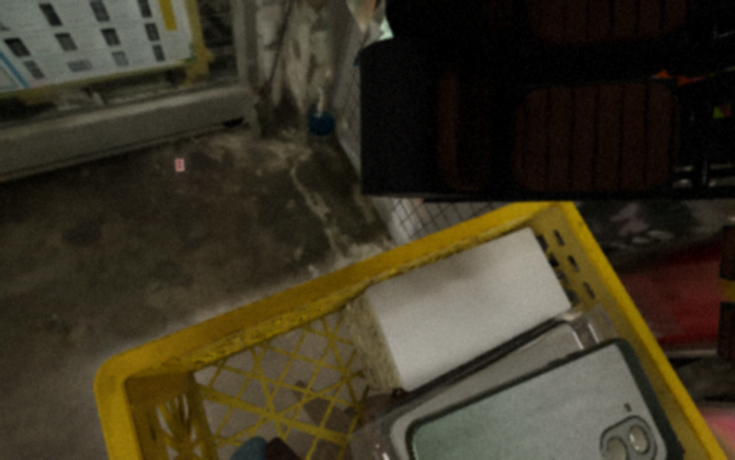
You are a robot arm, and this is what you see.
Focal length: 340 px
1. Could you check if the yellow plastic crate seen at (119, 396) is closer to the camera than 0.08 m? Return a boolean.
False
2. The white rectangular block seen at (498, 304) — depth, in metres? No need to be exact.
0.27 m
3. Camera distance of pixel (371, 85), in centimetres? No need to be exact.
4 cm
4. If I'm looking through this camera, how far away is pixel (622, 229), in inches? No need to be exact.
13 in
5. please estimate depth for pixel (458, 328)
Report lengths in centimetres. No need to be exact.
26 cm
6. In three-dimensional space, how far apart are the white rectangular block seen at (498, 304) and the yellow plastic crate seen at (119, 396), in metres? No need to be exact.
0.25 m
